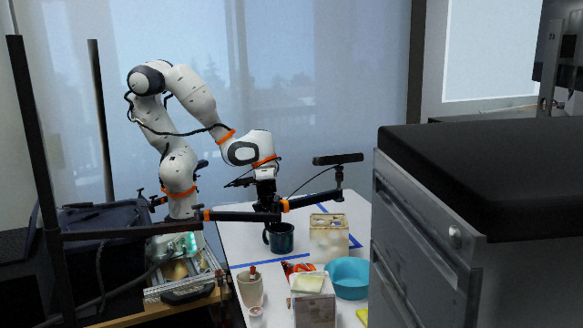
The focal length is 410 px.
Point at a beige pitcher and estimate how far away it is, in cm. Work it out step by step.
Pixel: (250, 299)
Edge pixels: (239, 291), (263, 285)
Apparent size = sqrt((263 - 239)^2 + (291 - 285)^2) = 25 px
Actual size ≈ 7.2 cm
Depth = focal length * actual size / apparent size = 410 * 7.2 / 25 = 118.1 cm
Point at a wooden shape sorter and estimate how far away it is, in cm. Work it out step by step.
Pixel: (326, 218)
Edge pixels: (312, 220), (344, 220)
Apparent size = 344 - 312 = 32 px
Actual size ≈ 11.6 cm
Depth = focal length * actual size / apparent size = 410 * 11.6 / 32 = 148.6 cm
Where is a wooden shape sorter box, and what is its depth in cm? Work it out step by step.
Pixel: (338, 246)
Edge pixels: (309, 238), (348, 238)
Apparent size = 348 - 309 = 39 px
Actual size ≈ 13.9 cm
Depth = focal length * actual size / apparent size = 410 * 13.9 / 39 = 146.1 cm
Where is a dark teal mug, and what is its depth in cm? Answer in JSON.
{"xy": [281, 234], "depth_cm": 152.4}
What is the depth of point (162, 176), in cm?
140.4
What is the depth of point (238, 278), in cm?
124.0
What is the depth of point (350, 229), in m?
1.755
